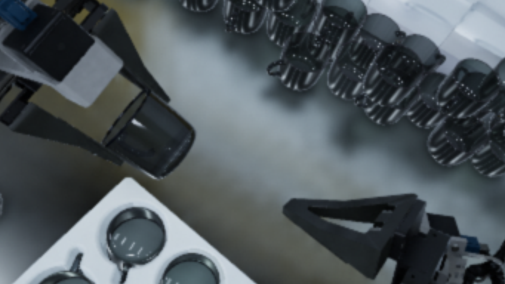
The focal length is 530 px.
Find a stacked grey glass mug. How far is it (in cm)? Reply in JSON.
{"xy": [473, 90], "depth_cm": 61.5}
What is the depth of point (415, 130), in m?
0.644
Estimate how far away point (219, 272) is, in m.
0.481
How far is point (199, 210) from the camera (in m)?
0.540
